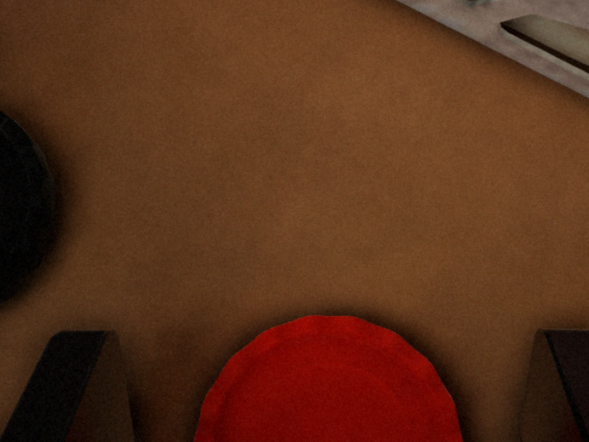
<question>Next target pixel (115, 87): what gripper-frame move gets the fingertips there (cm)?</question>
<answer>The end effector reaches pixel (115, 87) with its fingertips after moving 3.1 centimeters to the left, 2.5 centimeters up and 3.4 centimeters forward.</answer>
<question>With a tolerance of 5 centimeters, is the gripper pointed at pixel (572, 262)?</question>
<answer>Yep</answer>
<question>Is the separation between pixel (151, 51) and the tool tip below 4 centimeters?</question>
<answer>Nope</answer>
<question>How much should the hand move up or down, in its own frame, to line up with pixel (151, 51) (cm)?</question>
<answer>The gripper's vertical error to pixel (151, 51), expressed in its own frame, is 2.9 centimeters up.</answer>
